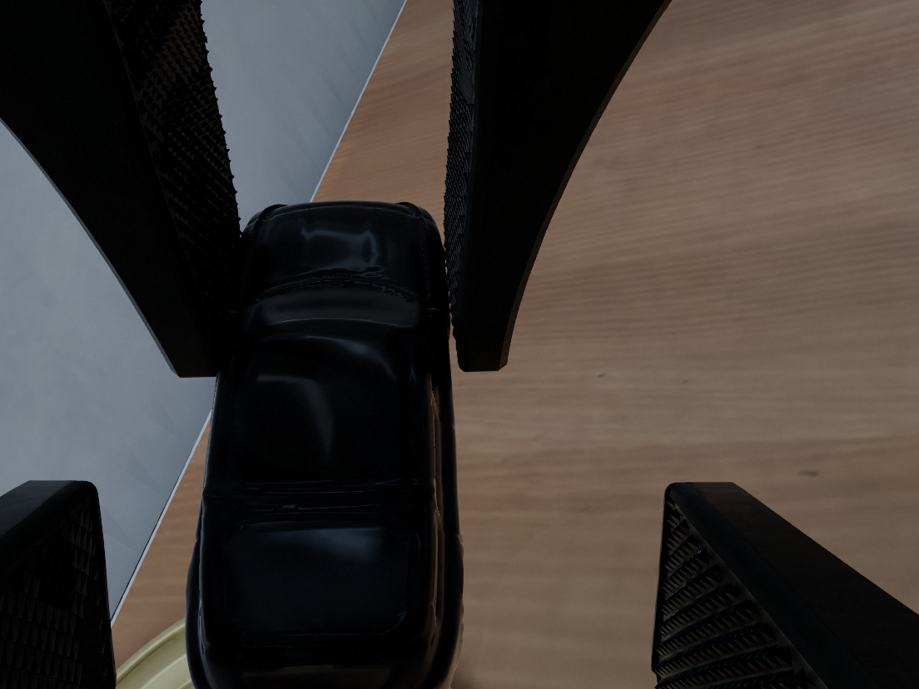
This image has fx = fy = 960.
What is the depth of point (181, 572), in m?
0.363
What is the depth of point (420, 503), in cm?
9.2
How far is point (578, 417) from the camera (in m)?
0.323
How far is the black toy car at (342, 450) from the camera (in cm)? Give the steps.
True span ~ 2.7 cm
Endpoints: (206, 450), (456, 450)
Span in the image = 456 - 206 = 250 px
Depth = focal length * true span / span in the image = 960 * 2.7 / 250 = 10.4 cm
